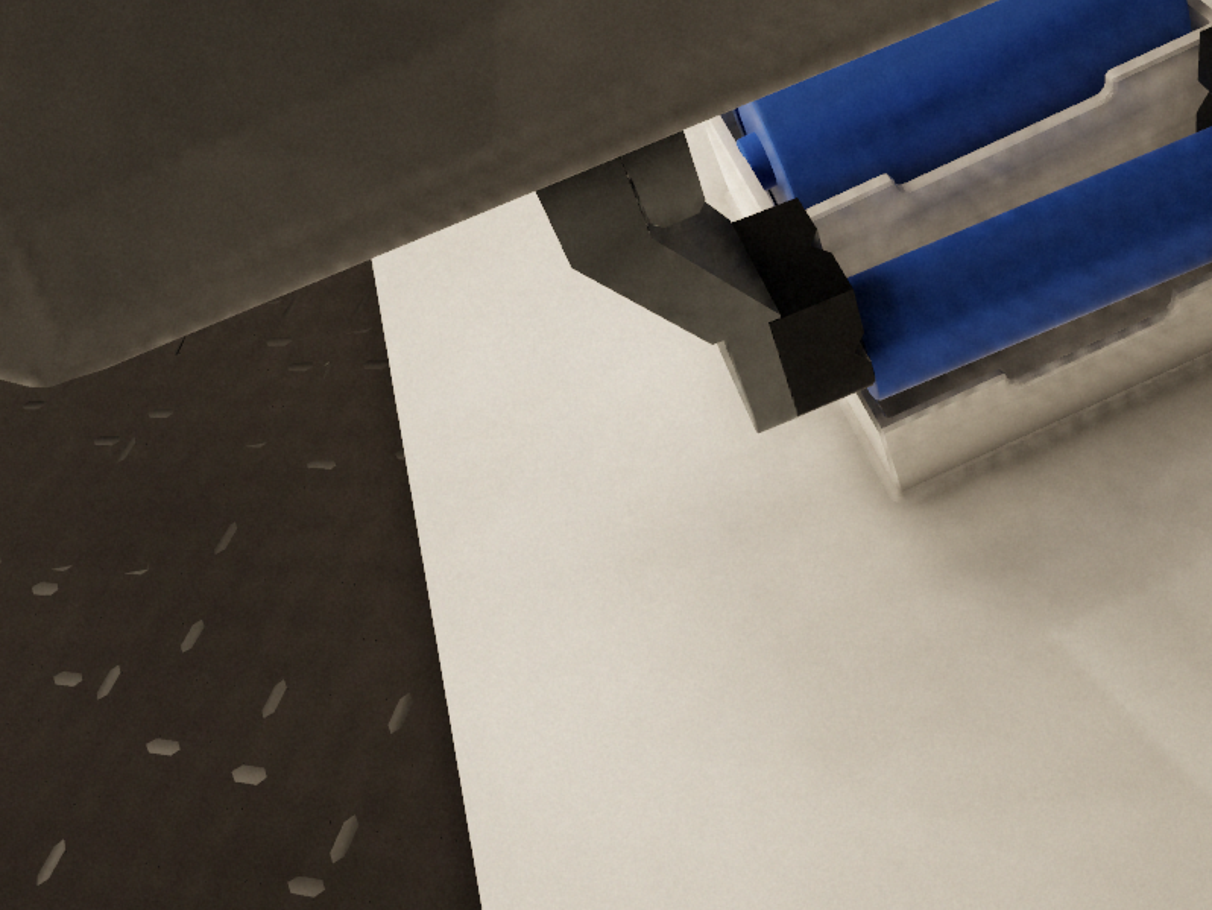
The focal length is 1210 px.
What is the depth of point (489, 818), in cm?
14.0
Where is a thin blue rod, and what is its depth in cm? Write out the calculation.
Location: (963, 281)
Opposite edges: (1033, 200), (1081, 316)
Span in the image = sqrt((1081 - 1033)**2 + (316 - 200)**2) = 126 px
True span ~ 1.5 cm
Depth = focal length * true span / span in the image = 1210 * 1.5 / 126 = 14.4 cm
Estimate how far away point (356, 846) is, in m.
0.151
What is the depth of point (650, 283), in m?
0.114
